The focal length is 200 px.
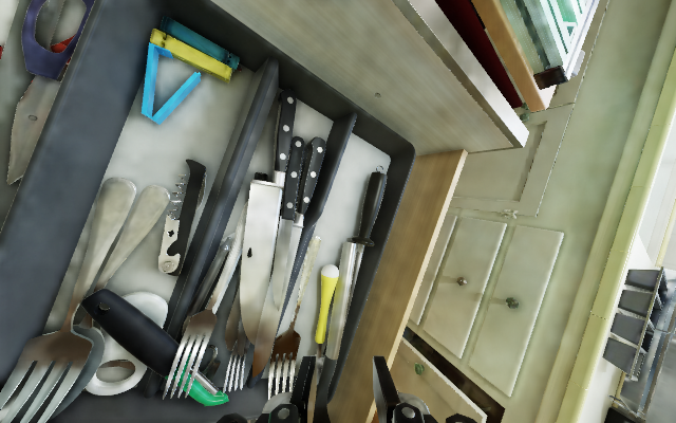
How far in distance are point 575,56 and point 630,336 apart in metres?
0.608

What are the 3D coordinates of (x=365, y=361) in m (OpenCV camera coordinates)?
(0.041, 0.217, 0.294)

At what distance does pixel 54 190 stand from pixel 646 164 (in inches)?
38.74

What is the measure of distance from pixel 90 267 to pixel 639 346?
0.942 meters

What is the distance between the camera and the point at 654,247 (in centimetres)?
67.4

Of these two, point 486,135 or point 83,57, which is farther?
point 486,135

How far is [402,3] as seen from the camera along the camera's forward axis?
0.472 feet

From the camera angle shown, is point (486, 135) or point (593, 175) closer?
point (486, 135)

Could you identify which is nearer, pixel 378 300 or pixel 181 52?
pixel 181 52

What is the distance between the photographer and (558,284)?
53.1 cm

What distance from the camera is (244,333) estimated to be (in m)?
0.247

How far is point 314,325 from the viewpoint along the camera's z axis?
31.0 centimetres

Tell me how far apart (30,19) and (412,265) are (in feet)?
1.398

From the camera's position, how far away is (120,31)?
0.540 ft

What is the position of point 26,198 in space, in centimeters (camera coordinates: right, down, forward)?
(-22.5, -1.0, 14.6)

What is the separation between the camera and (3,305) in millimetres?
154

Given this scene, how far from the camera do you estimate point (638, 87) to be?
53.2cm
